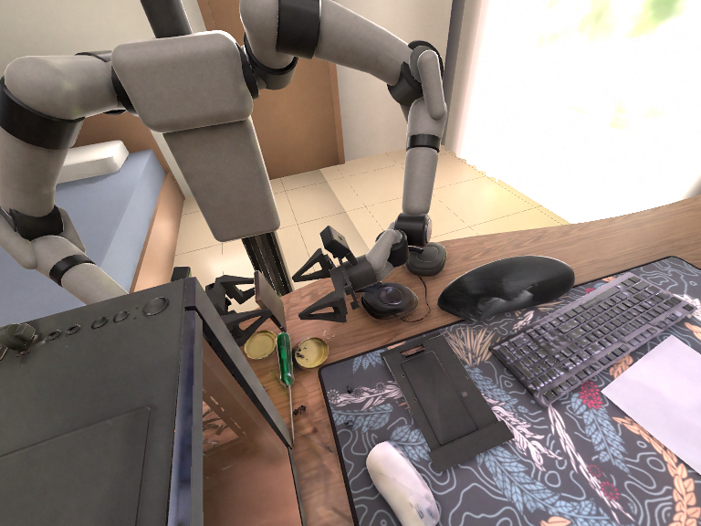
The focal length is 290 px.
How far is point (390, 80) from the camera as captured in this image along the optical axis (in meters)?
0.52

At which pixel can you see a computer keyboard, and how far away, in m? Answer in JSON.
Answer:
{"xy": [615, 309], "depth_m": 0.613}

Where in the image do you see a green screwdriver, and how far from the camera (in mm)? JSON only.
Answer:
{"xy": [286, 352], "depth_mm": 592}

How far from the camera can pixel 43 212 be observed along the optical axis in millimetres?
527

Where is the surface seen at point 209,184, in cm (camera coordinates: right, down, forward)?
(-30.6, -17.1, 63.3)

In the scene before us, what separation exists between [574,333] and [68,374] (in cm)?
74.2

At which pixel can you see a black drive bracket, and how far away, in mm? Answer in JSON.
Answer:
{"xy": [442, 375], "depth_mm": 538}

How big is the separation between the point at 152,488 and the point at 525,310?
2.285 feet

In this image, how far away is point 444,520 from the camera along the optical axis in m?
0.40

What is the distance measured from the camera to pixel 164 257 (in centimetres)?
201.7

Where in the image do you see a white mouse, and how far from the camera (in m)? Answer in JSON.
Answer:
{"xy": [393, 477], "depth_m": 0.411}

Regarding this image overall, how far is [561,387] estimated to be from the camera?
50.5 cm

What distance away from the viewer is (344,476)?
1.470ft

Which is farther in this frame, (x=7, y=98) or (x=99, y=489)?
(x=7, y=98)

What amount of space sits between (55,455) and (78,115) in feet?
1.65

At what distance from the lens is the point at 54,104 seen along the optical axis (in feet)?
1.33

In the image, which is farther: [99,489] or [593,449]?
[593,449]

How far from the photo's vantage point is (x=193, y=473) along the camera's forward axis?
150 mm

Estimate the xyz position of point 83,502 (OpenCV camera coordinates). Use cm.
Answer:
(-12.7, 11.4, 13.9)

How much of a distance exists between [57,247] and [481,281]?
831 millimetres

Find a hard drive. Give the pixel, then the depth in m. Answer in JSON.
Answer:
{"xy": [270, 297], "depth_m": 0.512}

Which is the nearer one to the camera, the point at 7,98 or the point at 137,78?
the point at 7,98
